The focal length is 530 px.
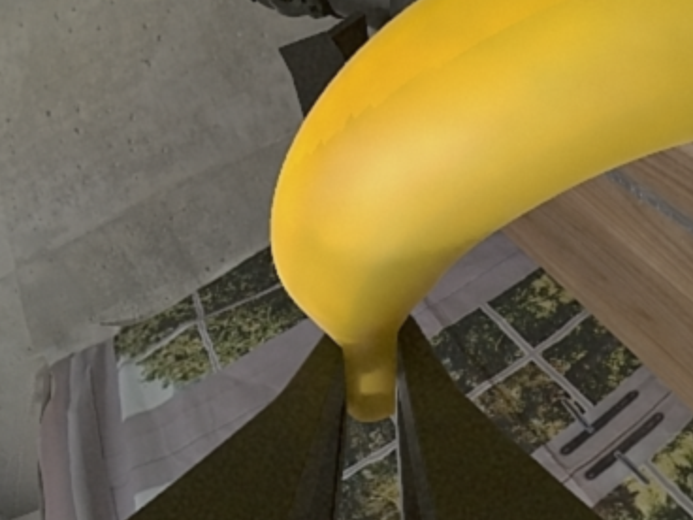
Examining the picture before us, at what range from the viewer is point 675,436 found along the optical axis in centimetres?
53.2

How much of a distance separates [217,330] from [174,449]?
0.224 m

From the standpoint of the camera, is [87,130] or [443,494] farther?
[87,130]

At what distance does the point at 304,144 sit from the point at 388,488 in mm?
630

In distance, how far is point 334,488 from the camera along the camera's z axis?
3.75 inches

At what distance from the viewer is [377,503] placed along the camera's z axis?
60.8cm

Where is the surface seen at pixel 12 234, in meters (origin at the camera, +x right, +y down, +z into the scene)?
(-0.607, -0.026, 0.830)

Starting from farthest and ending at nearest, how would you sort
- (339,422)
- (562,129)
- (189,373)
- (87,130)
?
(189,373) → (87,130) → (339,422) → (562,129)

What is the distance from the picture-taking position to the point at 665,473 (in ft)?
1.662

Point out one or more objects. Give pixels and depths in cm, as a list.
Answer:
- banana [464,93]: 5.3 cm

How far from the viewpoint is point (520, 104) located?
0.168ft

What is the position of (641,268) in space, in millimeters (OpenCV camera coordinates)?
(328, 18, 529)

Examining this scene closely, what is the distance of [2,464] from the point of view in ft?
3.854

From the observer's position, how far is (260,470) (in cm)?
6.1

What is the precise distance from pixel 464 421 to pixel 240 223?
38.06 inches

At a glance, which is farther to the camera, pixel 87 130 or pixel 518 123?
pixel 87 130

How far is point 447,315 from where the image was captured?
0.778 meters

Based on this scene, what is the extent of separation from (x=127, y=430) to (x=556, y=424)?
2.132ft
